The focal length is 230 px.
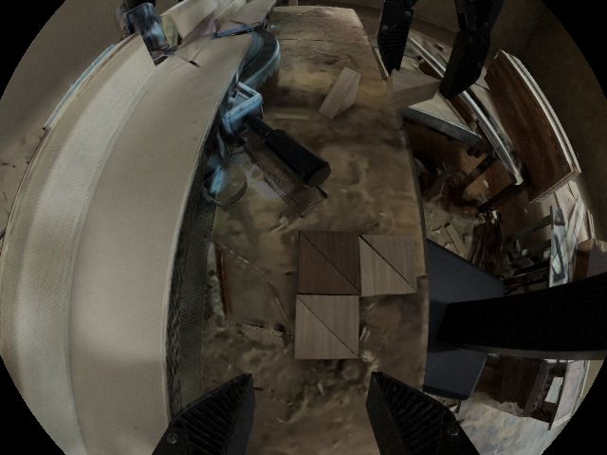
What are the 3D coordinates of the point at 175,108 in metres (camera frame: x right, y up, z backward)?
(-0.118, 0.111, -0.167)

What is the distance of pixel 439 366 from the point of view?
63.0 cm

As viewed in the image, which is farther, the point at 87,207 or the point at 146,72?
the point at 146,72

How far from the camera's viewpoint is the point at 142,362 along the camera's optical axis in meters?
0.098

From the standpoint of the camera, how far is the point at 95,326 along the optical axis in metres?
0.103

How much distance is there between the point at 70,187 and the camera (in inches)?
4.55

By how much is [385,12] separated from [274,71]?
0.184m

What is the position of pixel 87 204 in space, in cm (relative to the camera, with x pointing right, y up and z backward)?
(-19.1, 2.1, -13.5)

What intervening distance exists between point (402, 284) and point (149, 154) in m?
0.235

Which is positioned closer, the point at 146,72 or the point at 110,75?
the point at 110,75

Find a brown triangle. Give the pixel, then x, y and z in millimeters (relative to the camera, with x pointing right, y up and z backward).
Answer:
[322, 273], at (15, -36, -175)

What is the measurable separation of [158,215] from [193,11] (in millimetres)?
372

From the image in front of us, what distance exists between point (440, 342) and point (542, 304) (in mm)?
462

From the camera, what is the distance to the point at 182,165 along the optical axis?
0.473 ft

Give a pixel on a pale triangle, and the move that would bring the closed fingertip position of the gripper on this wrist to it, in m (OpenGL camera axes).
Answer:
[347,88], offset (0.050, 0.251, -0.144)

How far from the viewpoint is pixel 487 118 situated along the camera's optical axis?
2.490 feet

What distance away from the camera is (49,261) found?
0.309 ft

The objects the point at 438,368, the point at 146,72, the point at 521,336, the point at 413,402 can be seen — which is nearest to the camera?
the point at 413,402

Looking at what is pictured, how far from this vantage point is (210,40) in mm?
220
